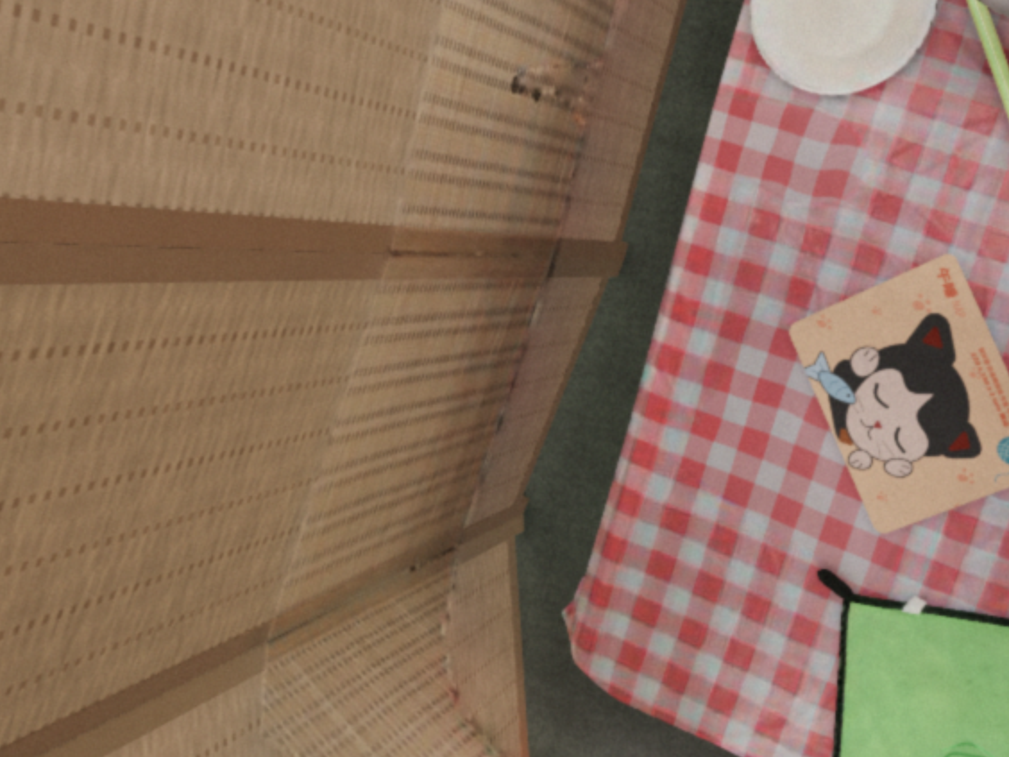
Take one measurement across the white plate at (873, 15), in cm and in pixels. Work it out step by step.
Real span ~ 20.6 cm
Edge pixels: (749, 1), (937, 1)
Apparent span = 937 - 749 = 188 px
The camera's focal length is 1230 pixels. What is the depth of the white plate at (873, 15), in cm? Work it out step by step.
Depth = focal length * real span / apparent span = 1230 * 20.6 / 188 = 134.8 cm
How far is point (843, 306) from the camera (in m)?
1.390
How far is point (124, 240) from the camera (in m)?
0.951
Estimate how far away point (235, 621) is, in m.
1.404
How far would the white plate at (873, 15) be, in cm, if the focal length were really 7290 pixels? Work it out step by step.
Depth = focal length * real span / apparent span = 7290 * 20.6 / 188 = 798.8 cm
